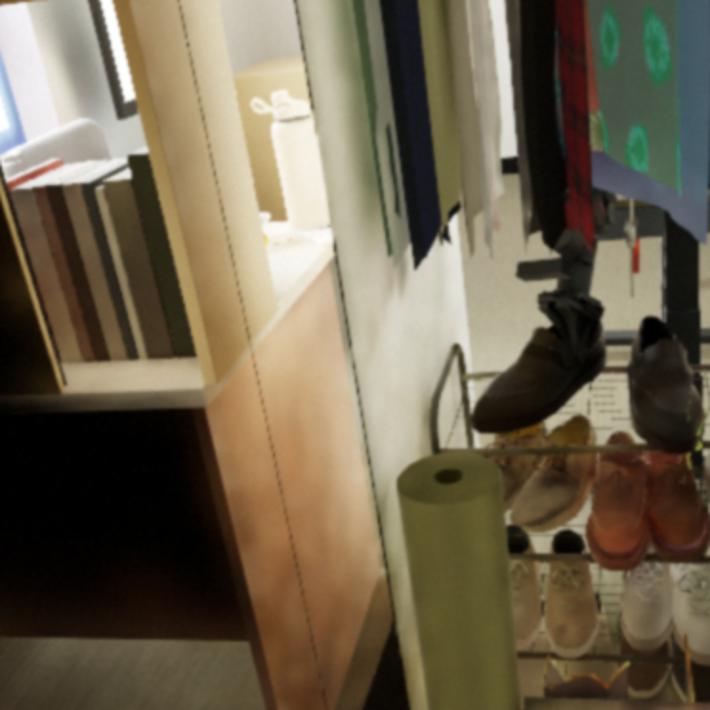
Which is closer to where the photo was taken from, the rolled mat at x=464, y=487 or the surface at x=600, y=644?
Looks like the rolled mat at x=464, y=487.
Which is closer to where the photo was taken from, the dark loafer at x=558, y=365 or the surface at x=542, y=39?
Looks like the surface at x=542, y=39.
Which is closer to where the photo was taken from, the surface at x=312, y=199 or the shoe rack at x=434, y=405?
Looks like the shoe rack at x=434, y=405.
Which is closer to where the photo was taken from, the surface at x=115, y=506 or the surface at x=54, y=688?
Looks like the surface at x=115, y=506.
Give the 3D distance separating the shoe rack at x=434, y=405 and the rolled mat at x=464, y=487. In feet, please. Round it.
approx 1 foot
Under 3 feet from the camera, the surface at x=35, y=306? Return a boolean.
false
